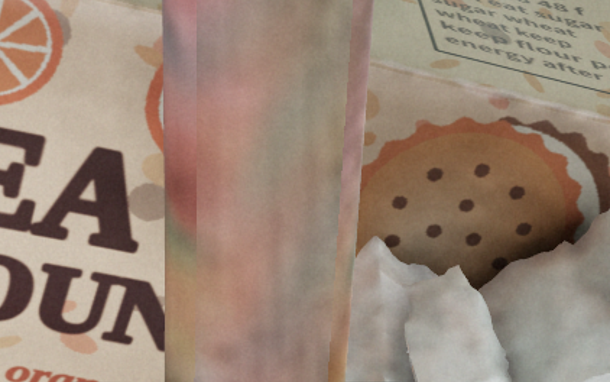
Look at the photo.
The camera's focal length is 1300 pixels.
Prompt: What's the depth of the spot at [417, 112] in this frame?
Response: 6.9 inches.

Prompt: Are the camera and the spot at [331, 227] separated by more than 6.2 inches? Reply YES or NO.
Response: NO.

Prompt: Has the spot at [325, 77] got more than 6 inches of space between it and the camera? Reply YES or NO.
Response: NO.

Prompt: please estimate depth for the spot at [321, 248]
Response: 3.5 inches.

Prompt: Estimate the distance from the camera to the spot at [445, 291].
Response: 6.9 inches.

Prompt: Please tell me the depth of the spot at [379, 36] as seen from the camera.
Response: 7.0 inches.

